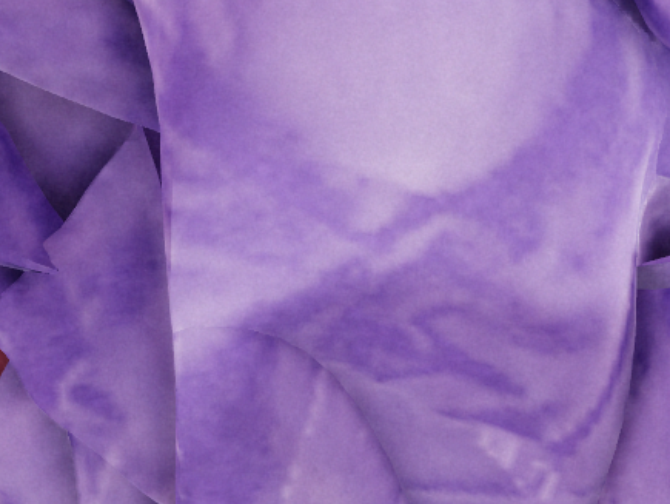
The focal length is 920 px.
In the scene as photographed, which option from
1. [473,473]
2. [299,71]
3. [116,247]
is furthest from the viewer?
[116,247]

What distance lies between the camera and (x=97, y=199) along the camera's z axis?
16.0 cm

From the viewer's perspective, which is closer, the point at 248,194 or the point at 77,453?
the point at 248,194

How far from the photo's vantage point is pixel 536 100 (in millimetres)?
122

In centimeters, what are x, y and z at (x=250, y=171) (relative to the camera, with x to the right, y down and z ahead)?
(-1.0, -1.0, 11.3)

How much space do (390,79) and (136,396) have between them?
0.068 meters

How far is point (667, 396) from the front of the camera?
12.9 centimetres

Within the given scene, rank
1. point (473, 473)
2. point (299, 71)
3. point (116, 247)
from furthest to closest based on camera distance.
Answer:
point (116, 247)
point (473, 473)
point (299, 71)

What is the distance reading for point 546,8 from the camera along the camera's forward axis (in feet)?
0.407

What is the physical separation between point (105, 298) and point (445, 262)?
6.1 centimetres

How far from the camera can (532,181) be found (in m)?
0.123

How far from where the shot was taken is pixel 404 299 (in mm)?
125

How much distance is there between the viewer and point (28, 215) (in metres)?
0.159

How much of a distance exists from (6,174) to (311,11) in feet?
0.233

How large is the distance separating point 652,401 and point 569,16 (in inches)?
2.21

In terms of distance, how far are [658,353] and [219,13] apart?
0.078m

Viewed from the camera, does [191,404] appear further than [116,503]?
No

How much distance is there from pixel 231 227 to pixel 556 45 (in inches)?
1.97

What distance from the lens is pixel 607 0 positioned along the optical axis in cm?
13.1

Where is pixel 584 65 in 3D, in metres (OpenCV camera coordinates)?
(0.034, -0.026, 0.126)

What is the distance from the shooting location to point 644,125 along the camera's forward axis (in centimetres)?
13.3

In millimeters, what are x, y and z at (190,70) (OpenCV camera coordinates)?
(-17, -21, 111)

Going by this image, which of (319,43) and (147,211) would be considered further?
(147,211)
